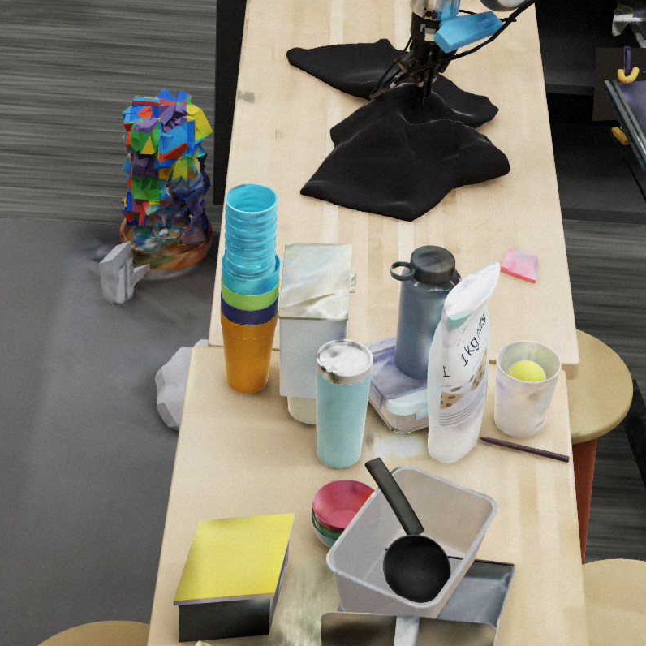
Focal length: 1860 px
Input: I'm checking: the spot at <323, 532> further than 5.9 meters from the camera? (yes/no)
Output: no
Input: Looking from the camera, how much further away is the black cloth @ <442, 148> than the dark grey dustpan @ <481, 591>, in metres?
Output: approx. 0.76 meters
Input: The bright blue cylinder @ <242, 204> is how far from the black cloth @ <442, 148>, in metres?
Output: approx. 0.71 meters
